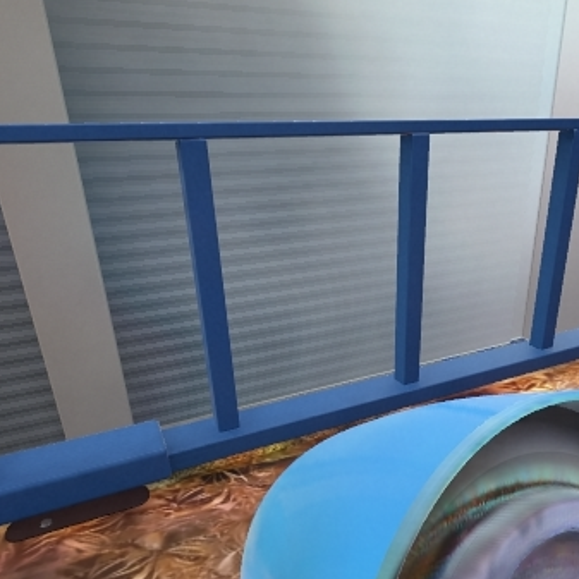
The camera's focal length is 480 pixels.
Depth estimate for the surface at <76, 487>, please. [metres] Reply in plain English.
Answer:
It's about 0.40 meters away.
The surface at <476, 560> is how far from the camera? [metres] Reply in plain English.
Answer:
Estimated at 0.11 meters.
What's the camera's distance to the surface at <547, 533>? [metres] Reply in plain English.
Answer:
About 0.12 meters from the camera.
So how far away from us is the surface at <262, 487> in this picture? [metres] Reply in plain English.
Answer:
Somewhere near 0.41 meters.
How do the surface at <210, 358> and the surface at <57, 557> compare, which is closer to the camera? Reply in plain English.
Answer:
The surface at <57, 557>, it seems.
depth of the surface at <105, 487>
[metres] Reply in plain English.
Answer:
I'd say 0.41 meters.
